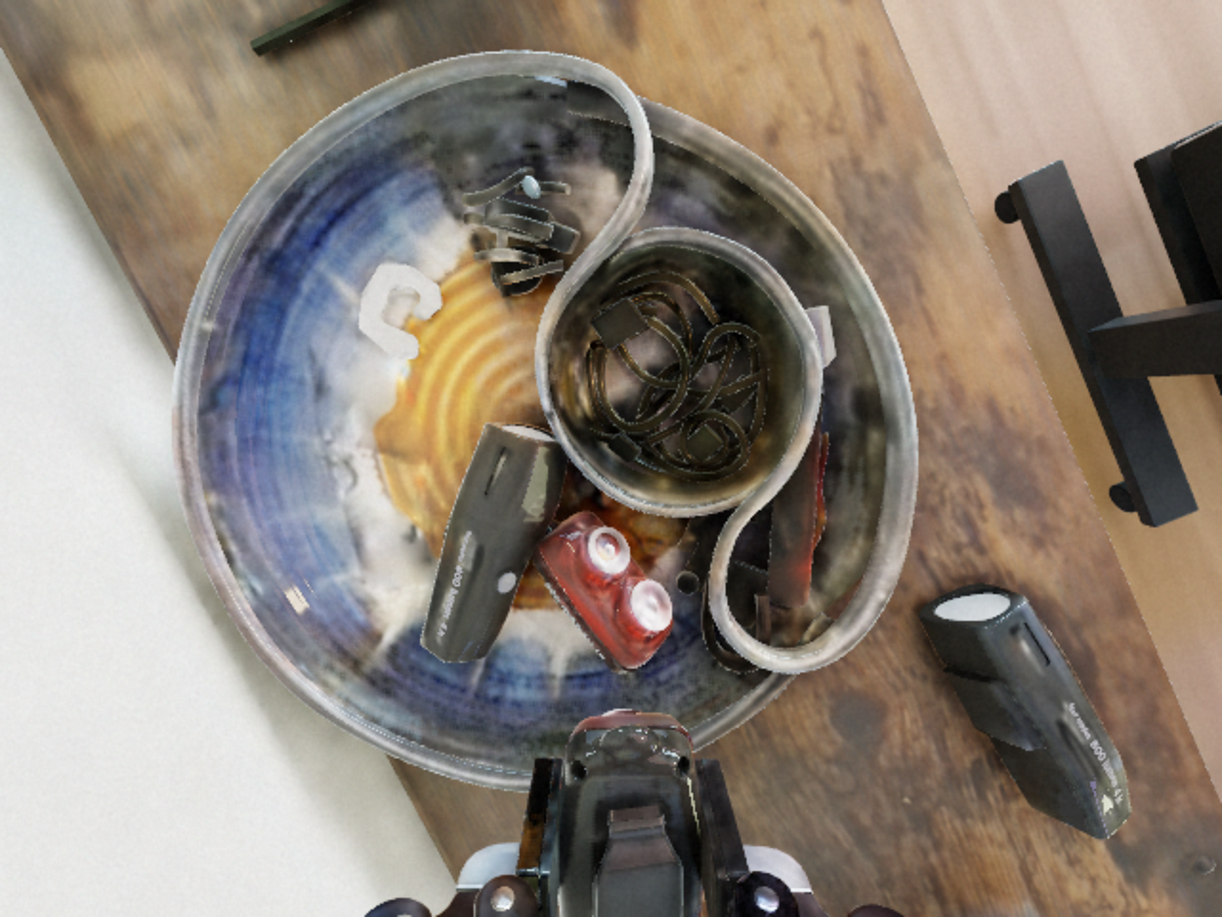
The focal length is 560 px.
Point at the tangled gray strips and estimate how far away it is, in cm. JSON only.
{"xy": [539, 230], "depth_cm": 20.7}
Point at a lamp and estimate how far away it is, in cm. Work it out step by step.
Position in the image: (1033, 740)
Opposite edges: (987, 736), (1080, 685)
Size in the image = √((1080 - 987)² + (736 - 685)²) = 106 px
Real size ≈ 4.2 cm
Distance = focal length × real size / size in the image = 560 × 4.2 / 106 = 22.2 cm
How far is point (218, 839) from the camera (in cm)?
19.2
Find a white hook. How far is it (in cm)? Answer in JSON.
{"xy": [392, 342], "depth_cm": 24.0}
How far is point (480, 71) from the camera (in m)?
0.197
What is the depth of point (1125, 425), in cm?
85.3
